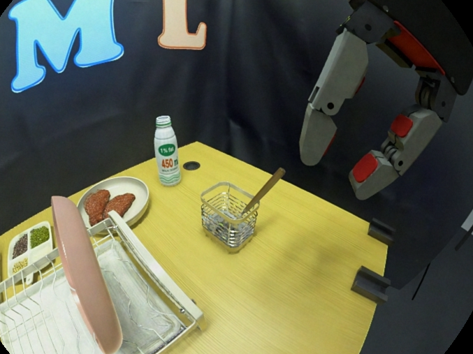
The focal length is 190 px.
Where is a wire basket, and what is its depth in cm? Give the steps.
Location: (234, 246)
Edges: (202, 192), (252, 233)
Apparent size = √((252 - 202)² + (233 - 192)²) = 65 px
Actual size ≈ 13.2 cm
Depth = focal length · actual size / apparent size = 190 · 13.2 / 65 = 38.6 cm
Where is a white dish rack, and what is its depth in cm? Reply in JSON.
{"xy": [156, 270], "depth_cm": 19.7}
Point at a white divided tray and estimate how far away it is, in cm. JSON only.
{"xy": [40, 248], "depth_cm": 28.5}
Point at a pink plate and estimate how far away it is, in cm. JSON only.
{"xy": [71, 220], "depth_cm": 13.4}
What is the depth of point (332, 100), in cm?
12.9
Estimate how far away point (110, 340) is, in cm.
10.9
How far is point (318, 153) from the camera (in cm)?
15.7
